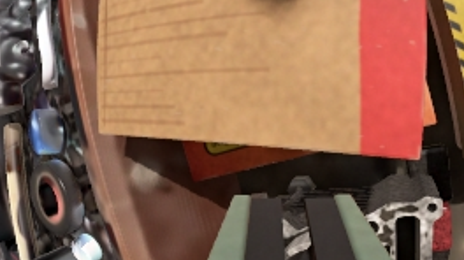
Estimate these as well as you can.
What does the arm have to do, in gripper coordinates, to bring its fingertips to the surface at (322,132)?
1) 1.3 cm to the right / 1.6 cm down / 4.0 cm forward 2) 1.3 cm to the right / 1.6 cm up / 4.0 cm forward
2
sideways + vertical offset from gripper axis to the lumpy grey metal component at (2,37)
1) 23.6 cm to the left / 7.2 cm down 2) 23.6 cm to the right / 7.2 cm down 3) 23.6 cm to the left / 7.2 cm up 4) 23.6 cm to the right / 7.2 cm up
3
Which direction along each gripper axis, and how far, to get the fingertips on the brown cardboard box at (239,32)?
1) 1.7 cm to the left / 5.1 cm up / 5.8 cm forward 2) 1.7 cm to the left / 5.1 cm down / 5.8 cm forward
1
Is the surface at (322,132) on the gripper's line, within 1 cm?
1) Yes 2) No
2
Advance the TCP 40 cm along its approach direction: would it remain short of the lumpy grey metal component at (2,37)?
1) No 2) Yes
1
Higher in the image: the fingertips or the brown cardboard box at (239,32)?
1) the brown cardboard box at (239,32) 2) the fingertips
1
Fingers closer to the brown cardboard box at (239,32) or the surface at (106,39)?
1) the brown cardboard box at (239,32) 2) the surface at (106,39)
1
